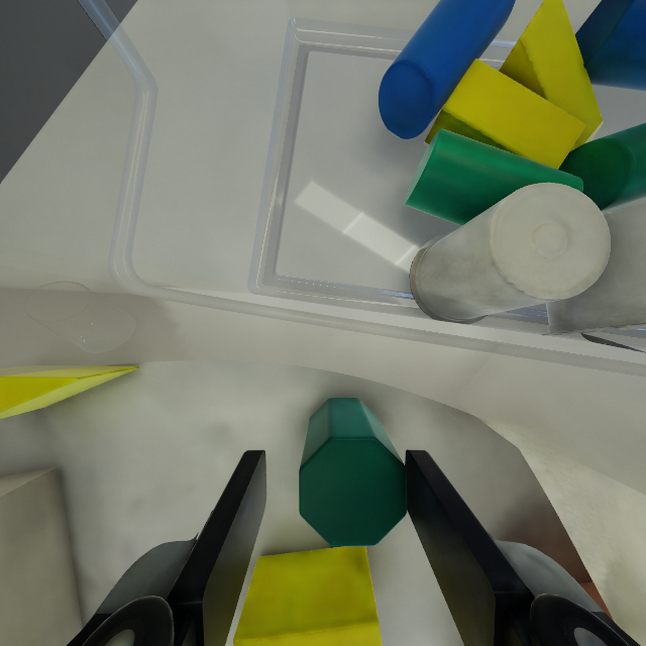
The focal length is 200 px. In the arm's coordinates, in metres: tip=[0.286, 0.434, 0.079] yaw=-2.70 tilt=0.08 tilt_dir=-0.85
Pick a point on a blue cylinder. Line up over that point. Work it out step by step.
Blue cylinder: pixel (407, 101)
Spot straight below the gripper: (332, 420)
Offset right in the picture ≈ 0.033 m
Offset up in the picture ≈ 0.156 m
Picture right, in the arm's axes = (cos(yaw), sin(yaw)) = (cos(-2.70), sin(-2.70)) = (-0.904, -0.427)
Picture up, in the arm's axes = (-sin(yaw), cos(yaw)) = (0.427, -0.904)
Move = offset right × picture right + offset up × picture up = 0.033 × (-0.904, -0.427) + 0.156 × (0.427, -0.904) = (0.037, -0.155) m
New position = tip + move = (0.286, 0.434) + (0.037, -0.155) = (0.323, 0.279) m
Length of the move = √(0.037² + (-0.155)²) = 0.159 m
Lined up before the move (within 0.02 m)? 0.159 ≥ 0.02, so no
